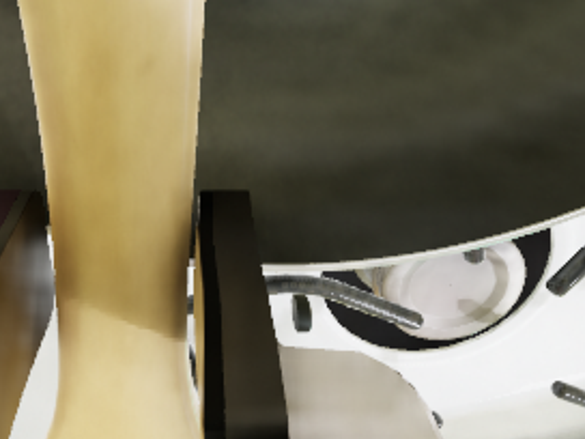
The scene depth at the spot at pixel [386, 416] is 48 mm.
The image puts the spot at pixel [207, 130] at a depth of 127 mm.
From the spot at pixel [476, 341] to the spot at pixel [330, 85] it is 192 mm.
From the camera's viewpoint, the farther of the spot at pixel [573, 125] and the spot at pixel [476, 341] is the spot at pixel [476, 341].
